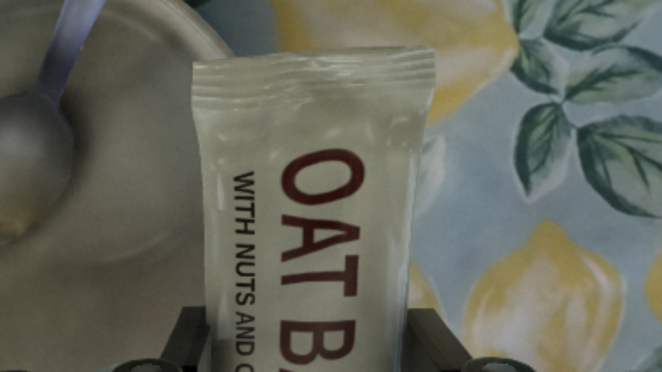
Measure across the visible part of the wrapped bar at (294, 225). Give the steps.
Physical size ≈ 3.9 cm
Edges: (204, 225), (413, 225)
Size in the image = 413 - 204 = 209 px
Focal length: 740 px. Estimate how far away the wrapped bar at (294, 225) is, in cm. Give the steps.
Distance from the camera = focal length · physical size / size in the image = 740 · 3.9 / 209 = 13.8 cm
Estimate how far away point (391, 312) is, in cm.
14.3
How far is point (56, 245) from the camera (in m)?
0.278
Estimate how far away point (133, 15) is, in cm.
24.8
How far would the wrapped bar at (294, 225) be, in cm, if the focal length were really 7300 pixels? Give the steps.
Distance from the camera = focal length · physical size / size in the image = 7300 · 3.9 / 209 = 136.2 cm
